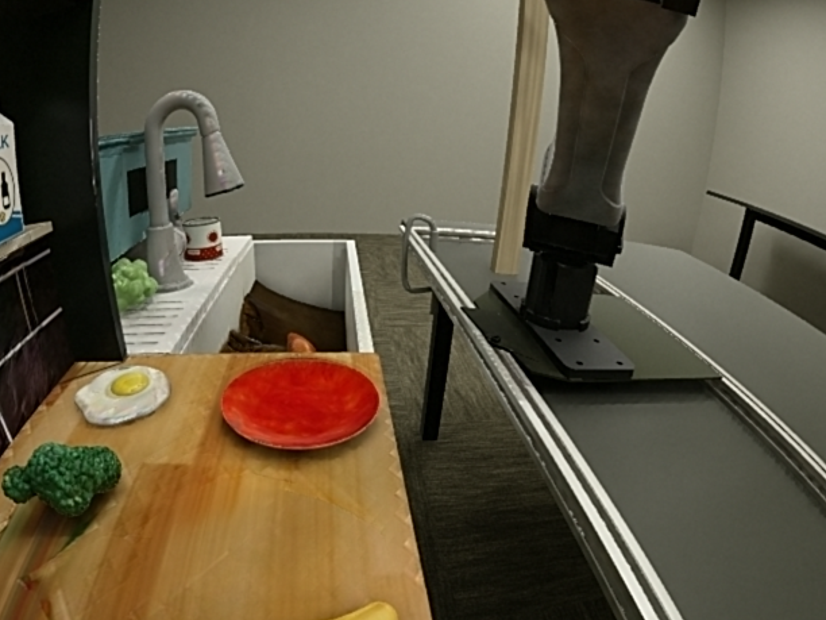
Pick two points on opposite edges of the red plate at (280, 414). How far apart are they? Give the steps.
True size ≈ 9.6 cm
Opposite edges: (221, 403), (380, 403)
Size in the image = 380 − 221 = 159 px
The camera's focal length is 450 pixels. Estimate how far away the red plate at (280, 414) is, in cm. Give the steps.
Depth = focal length × true size / size in the image = 450 × 9.6 / 159 = 27.2 cm
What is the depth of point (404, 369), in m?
1.46
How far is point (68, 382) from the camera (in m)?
0.28
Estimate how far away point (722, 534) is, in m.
0.22
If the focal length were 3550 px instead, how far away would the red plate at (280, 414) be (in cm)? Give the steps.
Depth = focal length × true size / size in the image = 3550 × 9.6 / 159 = 214.3 cm
